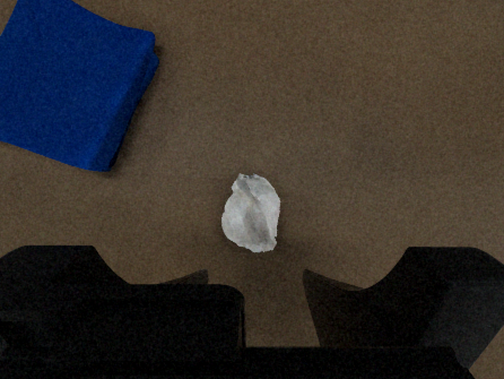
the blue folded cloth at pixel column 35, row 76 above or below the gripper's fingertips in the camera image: Above
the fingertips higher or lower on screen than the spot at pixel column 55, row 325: Higher
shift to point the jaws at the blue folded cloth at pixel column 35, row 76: Left by 25.9 cm and up by 14.5 cm
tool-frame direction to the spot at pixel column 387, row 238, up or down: Down
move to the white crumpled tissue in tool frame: Left by 1.6 cm, up by 0.5 cm and forward by 6.6 cm
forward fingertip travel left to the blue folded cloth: 14.5 cm
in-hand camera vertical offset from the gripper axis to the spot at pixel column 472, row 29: Up by 20.9 cm
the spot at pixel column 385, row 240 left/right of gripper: Right
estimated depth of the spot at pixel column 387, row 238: 23.0 cm
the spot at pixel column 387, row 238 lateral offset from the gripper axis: Right by 15.6 cm
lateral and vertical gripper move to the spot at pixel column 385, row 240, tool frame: Right by 15.4 cm and down by 3.6 cm
